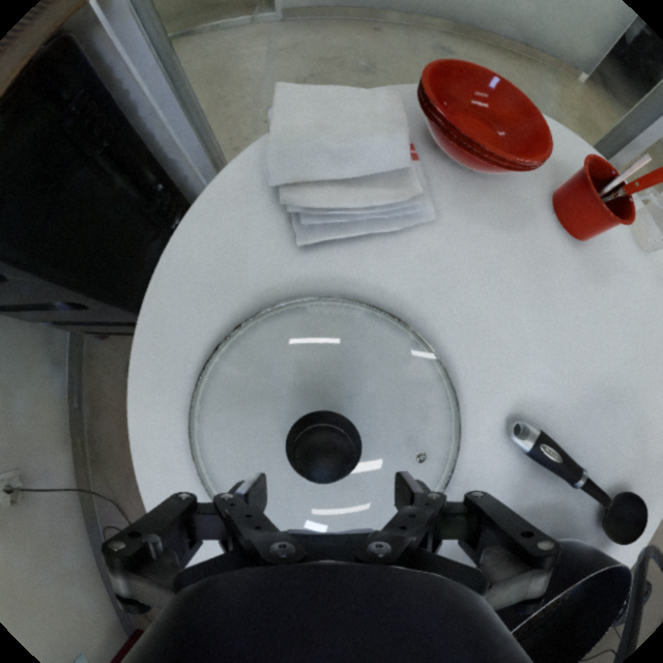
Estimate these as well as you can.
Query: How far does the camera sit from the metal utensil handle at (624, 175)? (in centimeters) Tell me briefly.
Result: The metal utensil handle at (624, 175) appears at a camera distance of 20.7 centimeters.
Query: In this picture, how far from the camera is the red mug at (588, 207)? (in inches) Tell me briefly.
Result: From the viewpoint of this photo, the red mug at (588, 207) is 9.0 inches away.
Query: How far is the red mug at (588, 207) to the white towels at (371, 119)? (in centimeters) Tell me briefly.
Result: The distance from the red mug at (588, 207) to the white towels at (371, 119) is 25.4 centimeters.
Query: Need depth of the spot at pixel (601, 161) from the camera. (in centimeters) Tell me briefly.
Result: In camera coordinates, the spot at pixel (601, 161) has a depth of 21.6 centimeters.
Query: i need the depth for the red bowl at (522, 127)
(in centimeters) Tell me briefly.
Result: In this image, the depth of the red bowl at (522, 127) is roughly 25.8 centimeters.
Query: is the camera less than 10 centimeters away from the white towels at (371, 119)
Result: Nope
